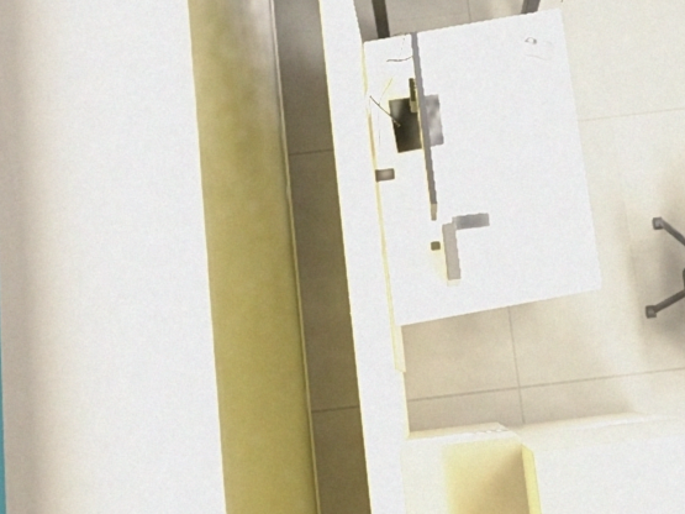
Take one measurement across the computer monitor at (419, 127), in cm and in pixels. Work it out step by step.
Real size ~ 16.3 cm
Edges: (393, 132), (442, 123)
Size in pixels = sqrt((442 - 393)**2 + (132 - 123)**2) = 50 px
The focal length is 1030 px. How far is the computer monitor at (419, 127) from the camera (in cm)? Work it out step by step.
Depth = focal length * real size / size in pixels = 1030 * 16.3 / 50 = 335.8 cm
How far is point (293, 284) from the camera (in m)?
3.870
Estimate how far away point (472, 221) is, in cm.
328.6
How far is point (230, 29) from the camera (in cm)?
309.8
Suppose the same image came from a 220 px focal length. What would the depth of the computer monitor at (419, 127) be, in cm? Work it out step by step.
Depth = focal length * real size / size in pixels = 220 * 16.3 / 50 = 71.7 cm
